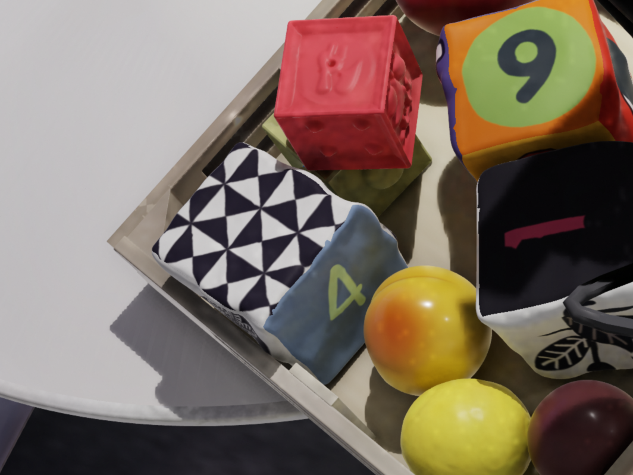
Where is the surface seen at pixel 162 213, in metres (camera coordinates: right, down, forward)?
(-0.078, -0.012, 1.003)

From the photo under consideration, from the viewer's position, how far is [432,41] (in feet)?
3.44

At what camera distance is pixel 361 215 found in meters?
0.93

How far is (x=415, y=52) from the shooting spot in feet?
3.44

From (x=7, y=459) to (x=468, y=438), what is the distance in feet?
5.11

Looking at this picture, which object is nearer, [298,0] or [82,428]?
[298,0]

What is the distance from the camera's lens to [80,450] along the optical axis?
2.33 metres

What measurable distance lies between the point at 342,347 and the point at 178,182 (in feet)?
0.41

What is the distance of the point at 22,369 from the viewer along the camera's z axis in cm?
105.9

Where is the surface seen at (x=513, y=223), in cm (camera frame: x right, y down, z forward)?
(8.8, -0.6, 88.5)

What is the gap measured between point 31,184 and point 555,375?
1.156 ft

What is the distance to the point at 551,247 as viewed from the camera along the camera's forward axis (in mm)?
871

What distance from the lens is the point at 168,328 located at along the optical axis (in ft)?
3.40

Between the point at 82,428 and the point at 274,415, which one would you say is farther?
the point at 82,428

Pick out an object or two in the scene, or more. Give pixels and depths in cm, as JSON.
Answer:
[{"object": "patterned cube", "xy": [269, 231], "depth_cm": 93.4}, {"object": "yellow fruit", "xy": [459, 440], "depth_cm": 88.0}, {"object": "red cube", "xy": [351, 93], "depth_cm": 92.4}]

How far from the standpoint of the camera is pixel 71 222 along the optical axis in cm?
109.2

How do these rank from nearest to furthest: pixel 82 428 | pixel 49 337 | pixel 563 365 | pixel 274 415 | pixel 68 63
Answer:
pixel 563 365 → pixel 274 415 → pixel 49 337 → pixel 68 63 → pixel 82 428

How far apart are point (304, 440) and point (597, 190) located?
137.5cm
